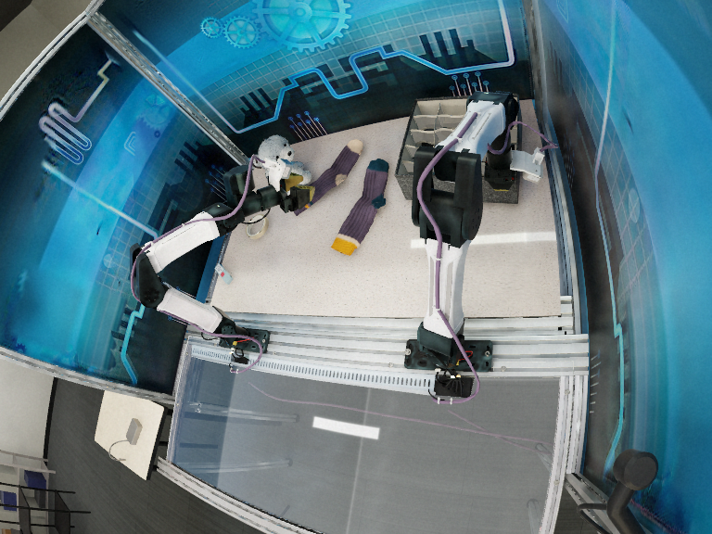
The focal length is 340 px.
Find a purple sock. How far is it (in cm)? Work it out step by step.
Location: (345, 159)
Edges: (295, 215), (363, 143)
Span in the image = sqrt((363 - 295)**2 + (215 - 143)**2) = 99 px
Actual span ~ 33.1 cm
Distance = focal length * actual span / span in the image = 340 * 33.1 / 99 = 113.7 cm
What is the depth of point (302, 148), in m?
1.26
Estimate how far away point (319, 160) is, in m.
1.19
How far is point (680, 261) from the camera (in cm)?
21.6
